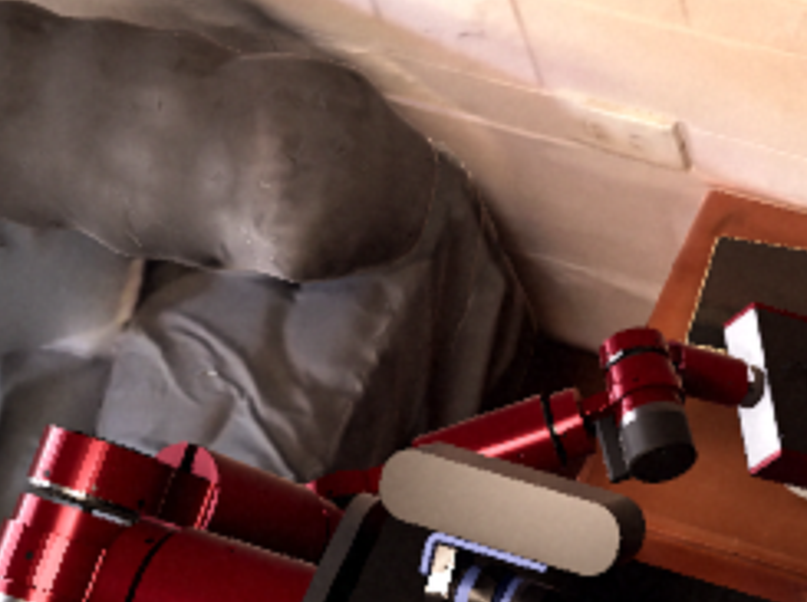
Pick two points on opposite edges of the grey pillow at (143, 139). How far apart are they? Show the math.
True span ≈ 22.3 cm
Edges: (123, 252), (164, 26)
Span in pixels = sqrt((164 - 123)^2 + (252 - 26)^2) = 230 px
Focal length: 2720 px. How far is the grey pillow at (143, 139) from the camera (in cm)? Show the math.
Distance = focal length * true span / span in pixels = 2720 * 22.3 / 230 = 263.7 cm
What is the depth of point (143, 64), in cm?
260.0
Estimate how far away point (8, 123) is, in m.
2.60
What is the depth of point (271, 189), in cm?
251.8
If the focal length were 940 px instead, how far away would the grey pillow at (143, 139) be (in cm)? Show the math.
Distance = focal length * true span / span in pixels = 940 * 22.3 / 230 = 91.1 cm
